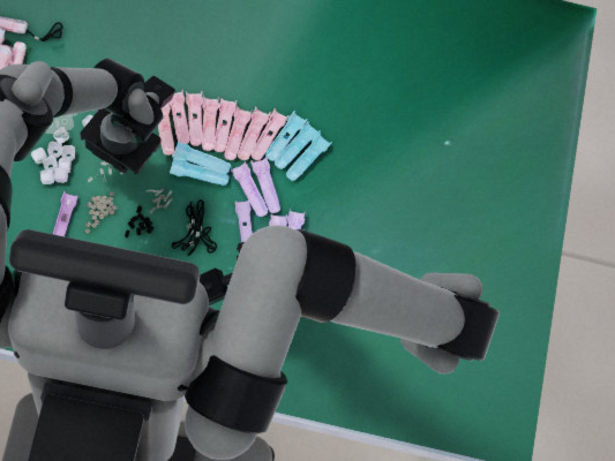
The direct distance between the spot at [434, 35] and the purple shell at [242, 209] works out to 0.4 m.
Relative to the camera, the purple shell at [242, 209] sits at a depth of 2.2 m.
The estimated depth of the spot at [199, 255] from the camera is 2.1 m.
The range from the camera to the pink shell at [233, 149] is 2.2 m.
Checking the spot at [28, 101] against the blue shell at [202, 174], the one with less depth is the spot at [28, 101].
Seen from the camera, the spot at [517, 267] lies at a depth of 2.2 m.
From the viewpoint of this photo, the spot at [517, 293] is 2.2 m away.
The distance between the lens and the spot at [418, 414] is 2.1 m.
